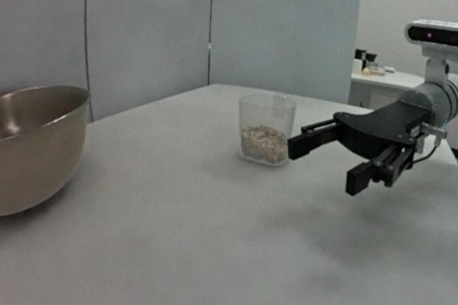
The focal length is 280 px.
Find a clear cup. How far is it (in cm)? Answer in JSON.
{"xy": [256, 135], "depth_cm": 33.4}
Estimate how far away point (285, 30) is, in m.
0.698
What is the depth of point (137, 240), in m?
0.204
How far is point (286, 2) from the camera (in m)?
0.670
